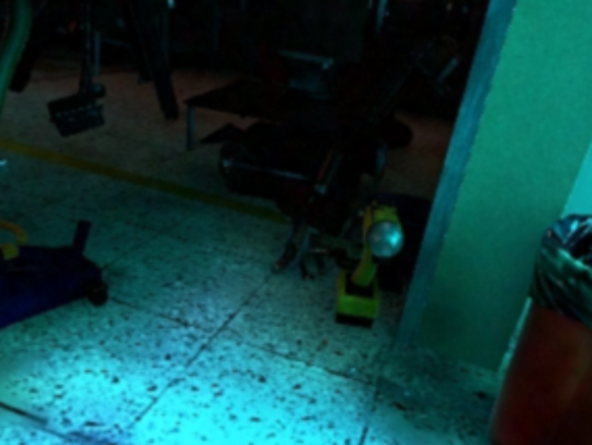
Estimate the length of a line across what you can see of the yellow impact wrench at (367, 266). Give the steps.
Physical size ≈ 25.7 cm
Endpoints: (347, 324), (391, 199)
Apparent size = √((391 - 347)² + (324 - 199)²) = 133 px
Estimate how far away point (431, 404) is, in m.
0.848
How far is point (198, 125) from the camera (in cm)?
220.7
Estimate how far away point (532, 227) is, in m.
0.832
